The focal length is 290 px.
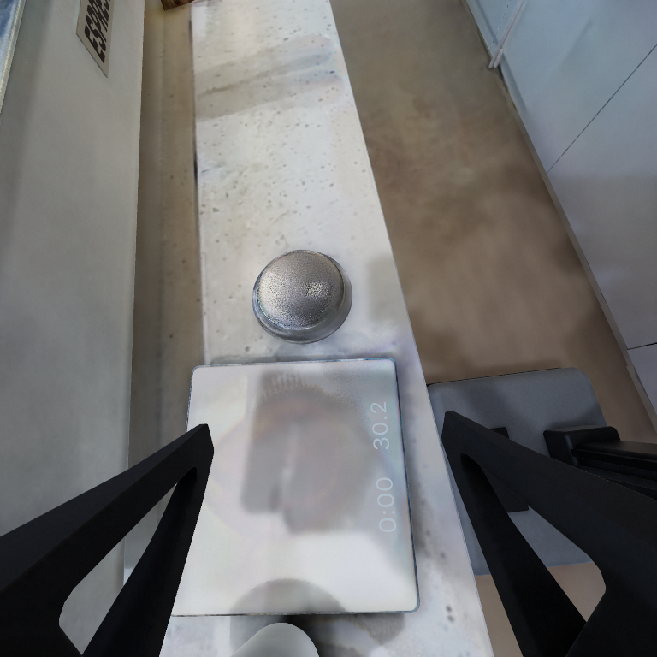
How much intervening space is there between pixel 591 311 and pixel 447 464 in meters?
0.836

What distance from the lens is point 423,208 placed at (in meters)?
1.226

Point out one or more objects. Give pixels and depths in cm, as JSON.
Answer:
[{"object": "round steel lid", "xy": [301, 292], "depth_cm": 19.0}]

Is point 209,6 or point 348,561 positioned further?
point 209,6

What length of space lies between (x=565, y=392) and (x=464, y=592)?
2.875 ft

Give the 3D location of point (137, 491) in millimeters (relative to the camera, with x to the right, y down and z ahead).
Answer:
(-45, 38, 68)

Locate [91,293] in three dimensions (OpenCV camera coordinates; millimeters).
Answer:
(-110, -16, 135)

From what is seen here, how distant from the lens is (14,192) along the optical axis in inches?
4.22

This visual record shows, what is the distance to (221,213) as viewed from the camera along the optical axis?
0.746 ft

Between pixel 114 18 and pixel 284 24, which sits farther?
pixel 284 24

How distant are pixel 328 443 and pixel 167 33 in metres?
0.416

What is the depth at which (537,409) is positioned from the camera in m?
0.794

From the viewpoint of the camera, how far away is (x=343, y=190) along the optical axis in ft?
0.751

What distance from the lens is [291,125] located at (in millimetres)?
250

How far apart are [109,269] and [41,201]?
0.127ft

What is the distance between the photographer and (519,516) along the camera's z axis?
2.378 ft

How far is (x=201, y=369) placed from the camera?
171mm
